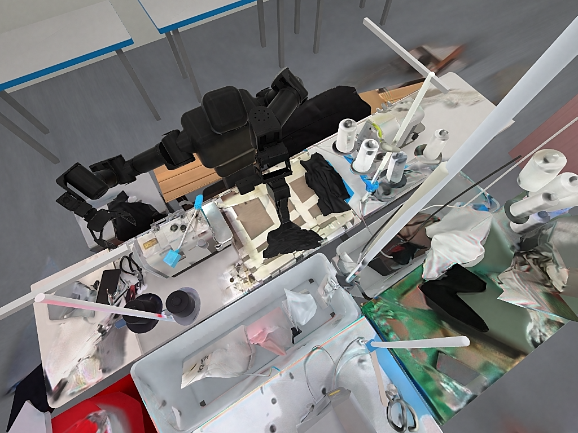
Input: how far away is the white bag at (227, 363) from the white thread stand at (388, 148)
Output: around 110.2 cm
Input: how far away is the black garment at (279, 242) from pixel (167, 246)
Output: around 45.6 cm
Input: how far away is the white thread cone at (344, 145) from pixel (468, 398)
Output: around 116.1 cm
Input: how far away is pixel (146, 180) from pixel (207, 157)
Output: around 87.0 cm
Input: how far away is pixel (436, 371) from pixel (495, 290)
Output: around 46.8 cm
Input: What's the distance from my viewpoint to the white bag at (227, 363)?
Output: around 120.5 cm
